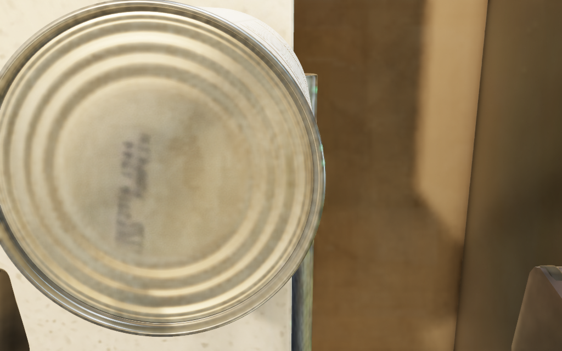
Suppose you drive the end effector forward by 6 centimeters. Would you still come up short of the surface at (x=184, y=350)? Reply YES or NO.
YES
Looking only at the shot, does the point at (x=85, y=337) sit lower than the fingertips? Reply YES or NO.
YES
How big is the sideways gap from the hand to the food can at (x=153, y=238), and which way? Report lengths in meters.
Left: 0.027 meters
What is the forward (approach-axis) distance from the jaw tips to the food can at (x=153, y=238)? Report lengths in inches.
0.8 inches
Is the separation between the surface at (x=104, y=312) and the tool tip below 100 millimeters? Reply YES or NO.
YES
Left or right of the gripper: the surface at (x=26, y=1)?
Left
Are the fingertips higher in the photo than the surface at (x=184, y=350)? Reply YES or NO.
YES
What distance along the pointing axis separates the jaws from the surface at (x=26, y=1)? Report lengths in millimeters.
138 millimeters
